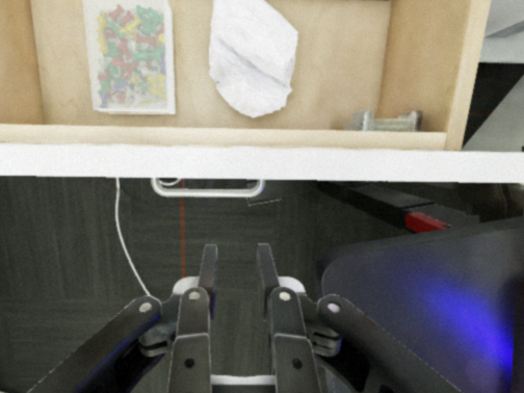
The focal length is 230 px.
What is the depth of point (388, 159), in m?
0.141
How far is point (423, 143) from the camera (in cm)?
16.0
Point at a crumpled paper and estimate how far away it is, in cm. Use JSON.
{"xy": [267, 53], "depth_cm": 18.1}
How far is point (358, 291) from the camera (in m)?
0.184
